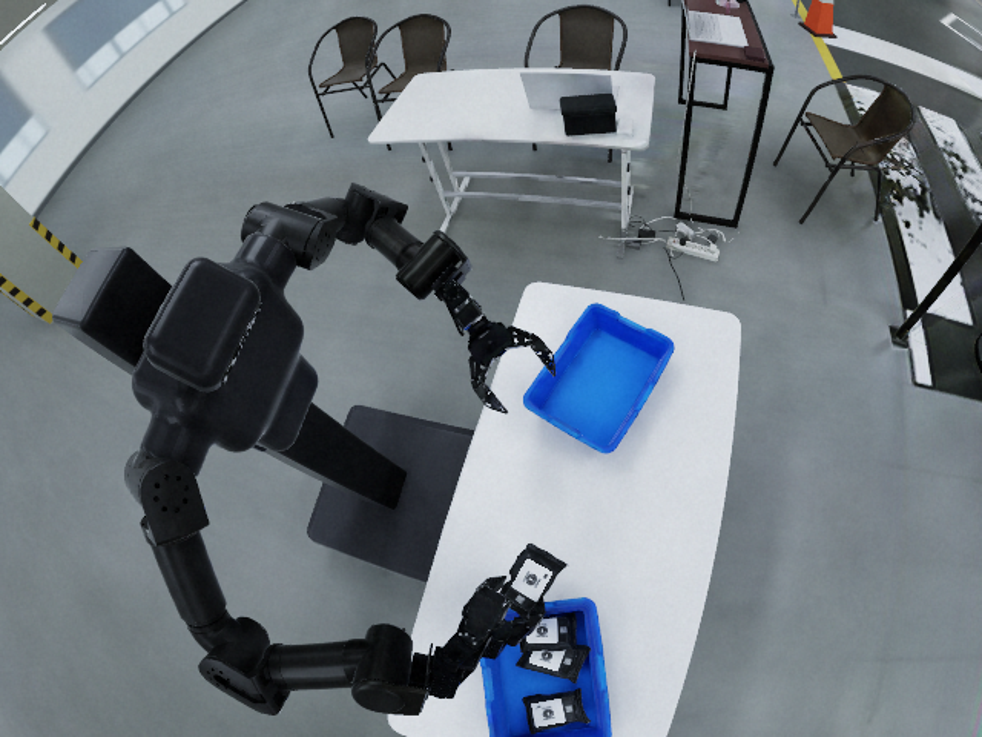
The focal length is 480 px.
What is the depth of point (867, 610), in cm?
126.8
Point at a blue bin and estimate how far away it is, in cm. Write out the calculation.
Location: (612, 396)
Opposite edges: (557, 349), (645, 402)
Size in the image = √((645 - 557)² + (402 - 349)²) = 103 px
Actual size ≈ 24.1 cm
Distance from the camera = focal length × actual size / size in the image = 480 × 24.1 / 103 = 112.3 cm
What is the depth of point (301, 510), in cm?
195.2
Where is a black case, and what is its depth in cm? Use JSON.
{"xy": [583, 115], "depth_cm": 154.0}
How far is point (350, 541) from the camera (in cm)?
157.6
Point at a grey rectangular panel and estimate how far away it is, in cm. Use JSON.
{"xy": [547, 88], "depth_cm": 161.7}
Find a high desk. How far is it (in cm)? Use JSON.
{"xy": [721, 51], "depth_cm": 137.6}
